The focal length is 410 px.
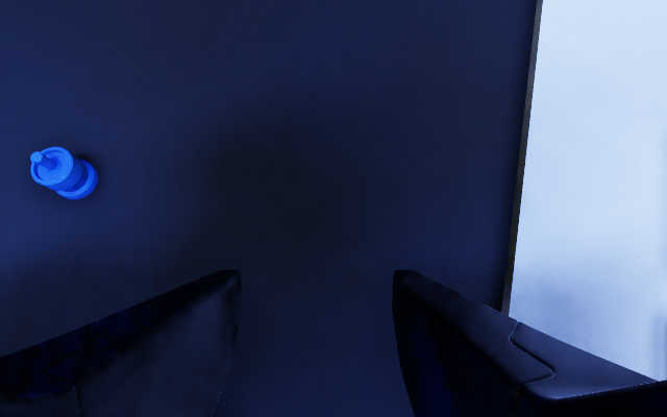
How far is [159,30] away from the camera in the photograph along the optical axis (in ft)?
0.548

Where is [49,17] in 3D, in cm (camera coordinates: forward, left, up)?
(16.9, 11.7, 7.9)

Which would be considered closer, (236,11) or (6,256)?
(6,256)

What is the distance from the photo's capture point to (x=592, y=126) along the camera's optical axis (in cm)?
14.8

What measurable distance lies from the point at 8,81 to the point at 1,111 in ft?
0.042

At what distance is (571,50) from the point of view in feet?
0.516

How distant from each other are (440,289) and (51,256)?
0.440 ft

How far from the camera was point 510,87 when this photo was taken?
6.31 inches

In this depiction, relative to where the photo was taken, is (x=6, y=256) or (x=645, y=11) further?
(x=645, y=11)

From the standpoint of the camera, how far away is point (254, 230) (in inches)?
5.67

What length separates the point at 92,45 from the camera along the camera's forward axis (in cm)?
16.5

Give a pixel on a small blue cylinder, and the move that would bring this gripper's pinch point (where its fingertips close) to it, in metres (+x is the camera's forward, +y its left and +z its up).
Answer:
(74, 185), offset (0.047, 0.085, 0.027)

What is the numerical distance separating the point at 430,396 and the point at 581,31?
15.9cm

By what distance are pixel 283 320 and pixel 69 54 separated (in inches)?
5.34

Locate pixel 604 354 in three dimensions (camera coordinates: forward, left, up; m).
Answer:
(0.127, -0.084, -0.045)

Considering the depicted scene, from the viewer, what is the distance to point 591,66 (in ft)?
0.510

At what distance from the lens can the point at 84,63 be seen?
0.534ft

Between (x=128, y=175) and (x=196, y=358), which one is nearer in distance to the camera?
(x=196, y=358)
